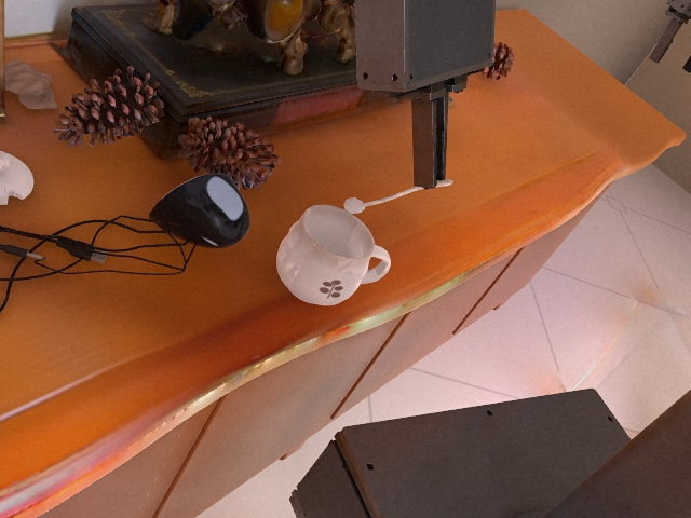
Between the brown pine cone seen at (133, 99) and the glossy black electronics seen at (213, 201), the distance is 160 mm.
Looking through the camera, the point at (662, 419) is about 815 mm away.
The camera sees the point at (583, 466) at a depth of 1122 mm.
The camera is separated from the point at (468, 469) by 1017 mm.
